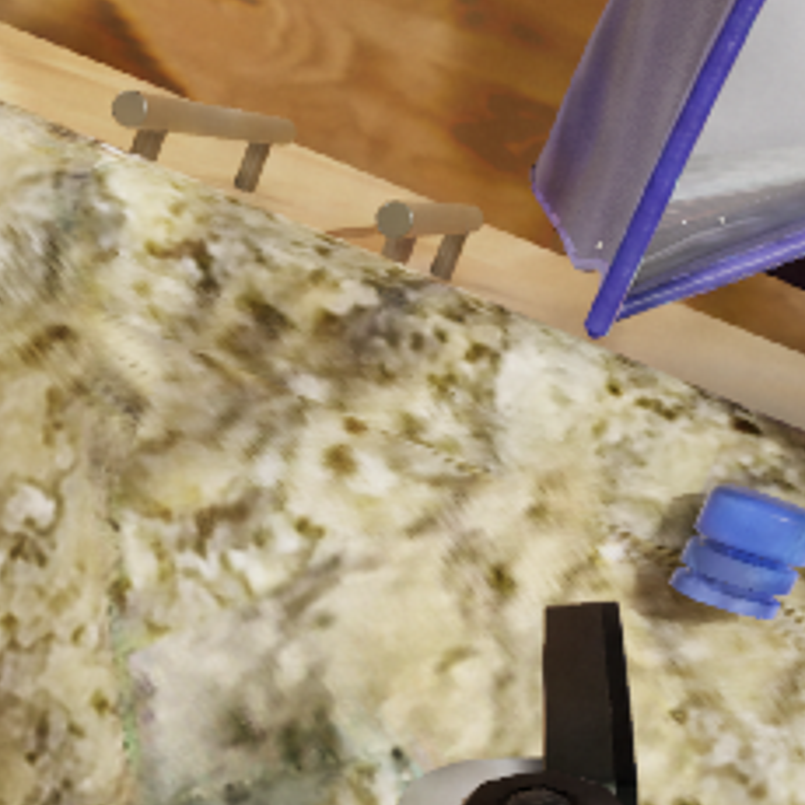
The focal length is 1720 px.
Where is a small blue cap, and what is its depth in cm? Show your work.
Pixel: (771, 544)
Edge pixels: (725, 608), (773, 497)
Apparent span = √((773 − 725)² + (608 − 497)²) = 121 px
Real span ≈ 2.4 cm
Distance = focal length × real span ÷ apparent span = 1720 × 2.4 ÷ 121 = 34.1 cm
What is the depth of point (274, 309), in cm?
36.2
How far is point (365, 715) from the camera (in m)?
0.37
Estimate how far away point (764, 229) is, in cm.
22.7
